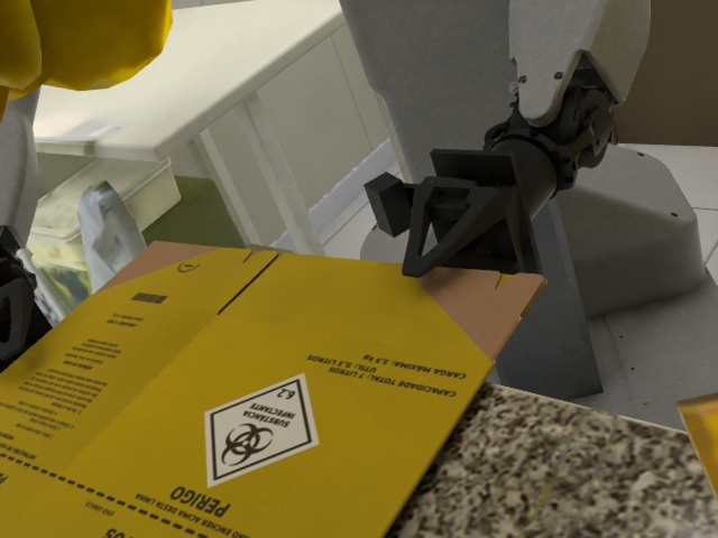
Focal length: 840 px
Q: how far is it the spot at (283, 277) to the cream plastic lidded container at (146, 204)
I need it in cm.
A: 90.2 cm.
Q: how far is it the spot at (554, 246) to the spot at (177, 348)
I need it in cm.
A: 51.2 cm.
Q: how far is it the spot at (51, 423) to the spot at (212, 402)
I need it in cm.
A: 12.7 cm.
